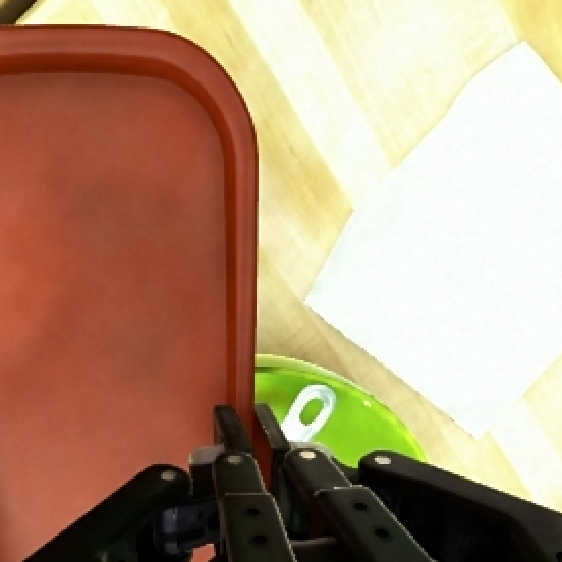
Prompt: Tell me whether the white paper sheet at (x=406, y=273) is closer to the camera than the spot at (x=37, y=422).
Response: No

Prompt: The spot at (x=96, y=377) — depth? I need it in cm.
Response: 15.5cm

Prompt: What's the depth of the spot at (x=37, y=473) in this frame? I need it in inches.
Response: 6.0in

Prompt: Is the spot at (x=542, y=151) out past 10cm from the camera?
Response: Yes

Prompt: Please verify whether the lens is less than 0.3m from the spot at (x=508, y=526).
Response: Yes

